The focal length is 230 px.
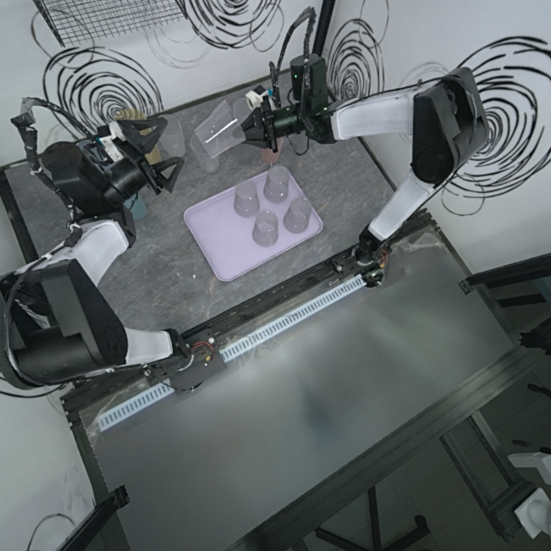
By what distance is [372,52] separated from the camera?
0.785 meters

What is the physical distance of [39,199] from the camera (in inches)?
27.91

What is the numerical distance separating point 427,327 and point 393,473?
113.7 cm

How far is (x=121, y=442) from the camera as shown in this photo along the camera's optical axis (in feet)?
1.808

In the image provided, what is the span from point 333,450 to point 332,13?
1376 millimetres

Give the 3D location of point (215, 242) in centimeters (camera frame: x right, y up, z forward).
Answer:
(-18.7, 9.6, 72.4)

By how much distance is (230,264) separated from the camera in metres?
0.710

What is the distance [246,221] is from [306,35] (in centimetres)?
42.7

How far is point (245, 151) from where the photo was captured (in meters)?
0.829

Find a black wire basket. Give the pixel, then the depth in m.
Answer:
[49, 24], 0.447 m

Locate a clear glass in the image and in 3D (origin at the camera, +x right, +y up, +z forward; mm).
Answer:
(267,225), at (-22, 134, 659)

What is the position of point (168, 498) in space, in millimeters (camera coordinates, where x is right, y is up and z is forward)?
(-267, -555, 528)

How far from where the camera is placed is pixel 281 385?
627mm

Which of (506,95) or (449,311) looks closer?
(506,95)

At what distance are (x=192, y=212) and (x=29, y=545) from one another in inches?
31.15

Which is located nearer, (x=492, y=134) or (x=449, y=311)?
(x=492, y=134)

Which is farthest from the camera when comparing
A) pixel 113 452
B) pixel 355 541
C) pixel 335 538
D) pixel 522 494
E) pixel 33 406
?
pixel 355 541

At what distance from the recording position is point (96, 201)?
398mm

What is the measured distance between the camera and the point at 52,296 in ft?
0.727
